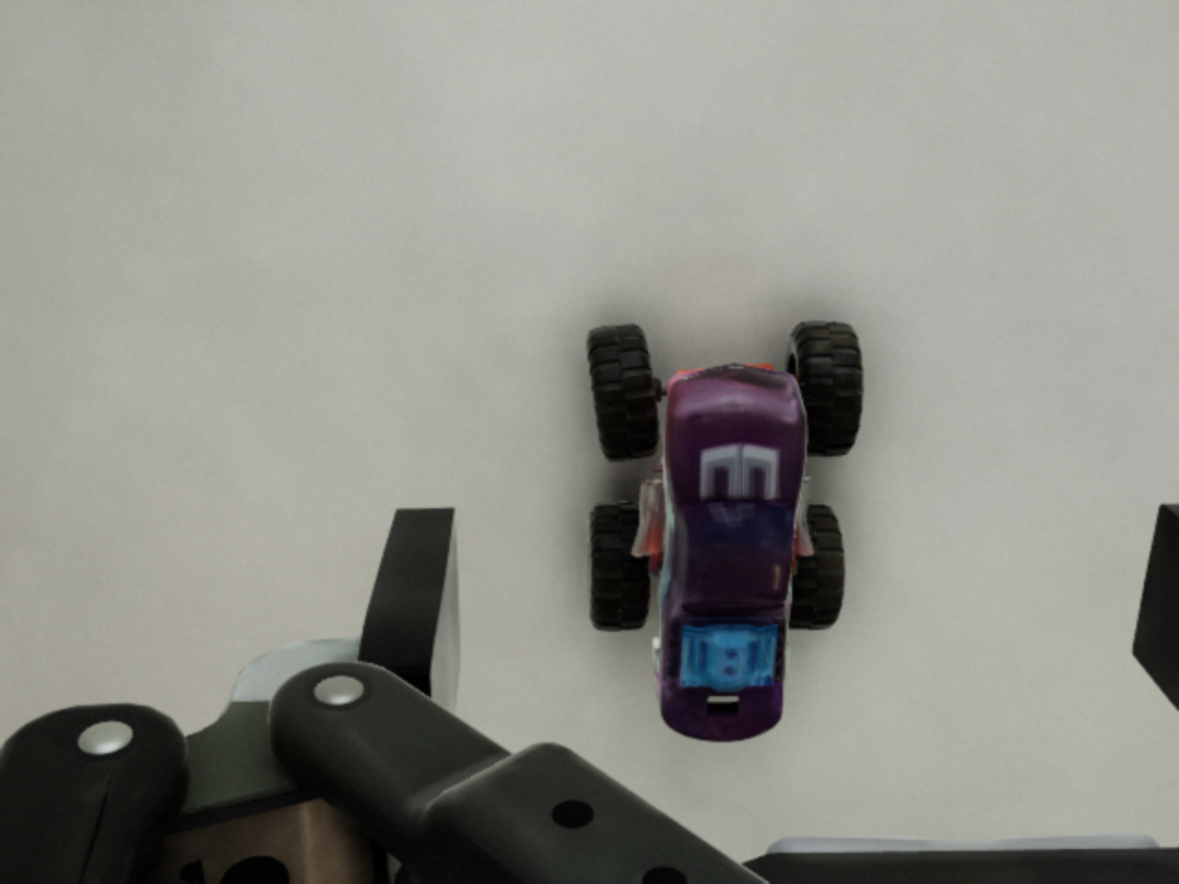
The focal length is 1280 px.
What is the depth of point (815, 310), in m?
0.268
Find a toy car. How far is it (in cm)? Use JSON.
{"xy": [730, 455], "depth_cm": 23.1}
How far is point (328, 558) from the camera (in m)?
0.287
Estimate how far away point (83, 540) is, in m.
0.283
